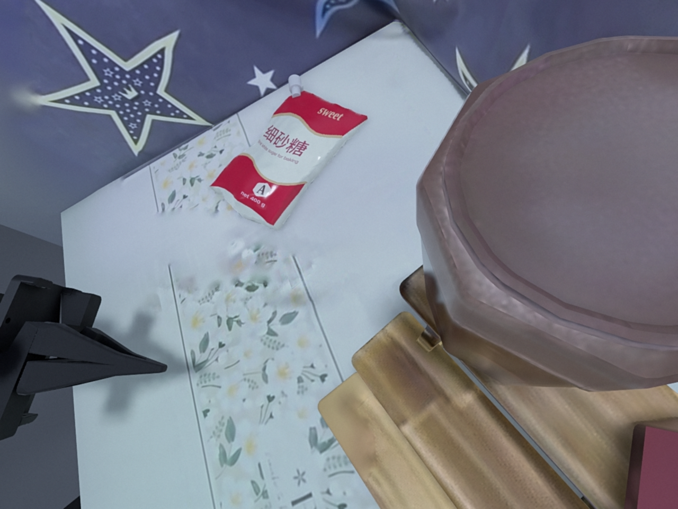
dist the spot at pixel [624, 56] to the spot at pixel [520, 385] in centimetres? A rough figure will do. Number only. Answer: 10
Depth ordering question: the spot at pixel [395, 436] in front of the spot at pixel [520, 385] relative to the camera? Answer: No.
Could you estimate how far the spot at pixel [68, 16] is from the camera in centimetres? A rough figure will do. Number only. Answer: 34
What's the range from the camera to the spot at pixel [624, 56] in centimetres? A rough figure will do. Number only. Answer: 6
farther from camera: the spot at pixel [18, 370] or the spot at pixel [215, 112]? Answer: spot at pixel [215, 112]
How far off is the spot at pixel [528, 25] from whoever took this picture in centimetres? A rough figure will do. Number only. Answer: 23
